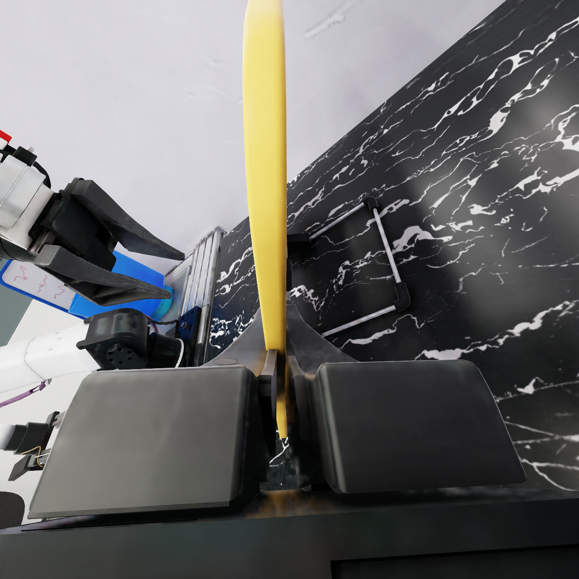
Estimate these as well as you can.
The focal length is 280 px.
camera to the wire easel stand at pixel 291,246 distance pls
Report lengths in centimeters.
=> 39.1 cm
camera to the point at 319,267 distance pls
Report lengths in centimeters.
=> 36.3 cm
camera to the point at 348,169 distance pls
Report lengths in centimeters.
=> 40.5 cm
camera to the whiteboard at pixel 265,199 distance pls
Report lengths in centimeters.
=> 4.3 cm
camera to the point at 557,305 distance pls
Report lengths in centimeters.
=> 18.8 cm
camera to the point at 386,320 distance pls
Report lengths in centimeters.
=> 26.8 cm
